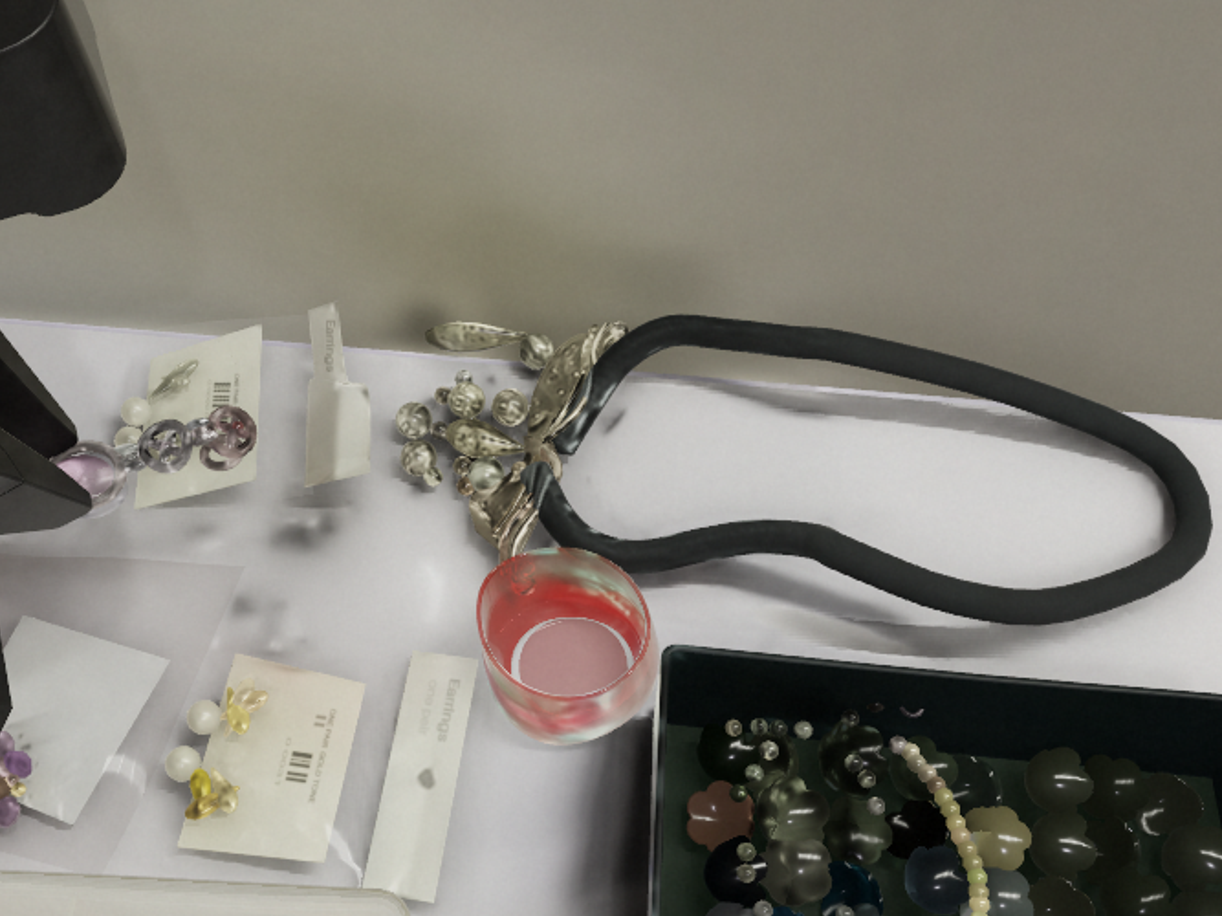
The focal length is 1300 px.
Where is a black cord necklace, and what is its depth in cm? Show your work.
Pixel: (493, 512)
Endpoints: (397, 411), (1210, 512)
Size in the image = √((1210 − 397)² + (512 − 411)²) = 819 px
Real size ≈ 21.8 cm
Depth = focal length × real size / size in the image = 1300 × 21.8 / 819 = 34.6 cm
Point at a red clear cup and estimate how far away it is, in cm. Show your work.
Pixel: (546, 704)
Endpoints: (547, 547), (590, 739)
Size in the image = √((590 − 547)² + (739 − 547)²) = 197 px
Real size ≈ 4.7 cm
Depth = focal length × real size / size in the image = 1300 × 4.7 / 197 = 31.0 cm
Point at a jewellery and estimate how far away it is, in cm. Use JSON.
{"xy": [103, 458], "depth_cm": 29.8}
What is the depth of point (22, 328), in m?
0.384
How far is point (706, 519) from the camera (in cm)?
35.1
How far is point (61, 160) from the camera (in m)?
0.187
